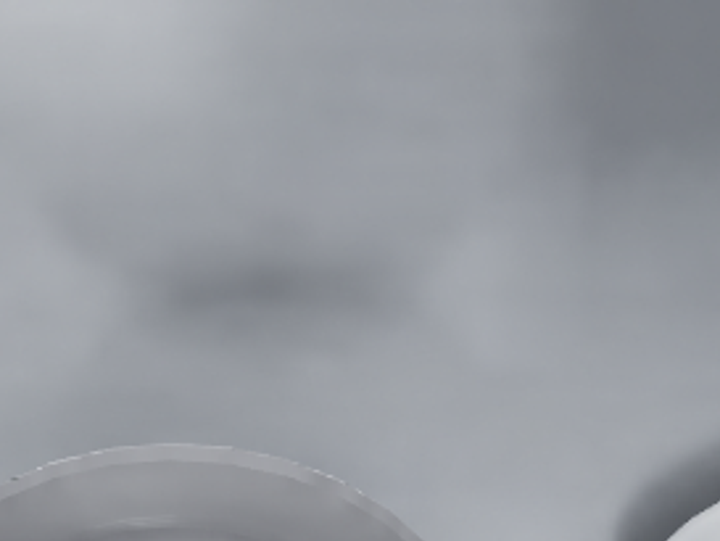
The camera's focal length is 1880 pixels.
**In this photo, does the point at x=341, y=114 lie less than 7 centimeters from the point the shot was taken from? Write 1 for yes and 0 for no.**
0

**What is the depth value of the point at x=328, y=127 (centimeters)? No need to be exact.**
about 11 centimeters

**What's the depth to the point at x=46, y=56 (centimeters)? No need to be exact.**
about 11 centimeters

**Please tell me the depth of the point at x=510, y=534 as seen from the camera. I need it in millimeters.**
about 130 millimeters

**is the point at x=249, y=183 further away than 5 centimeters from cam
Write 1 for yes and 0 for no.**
1

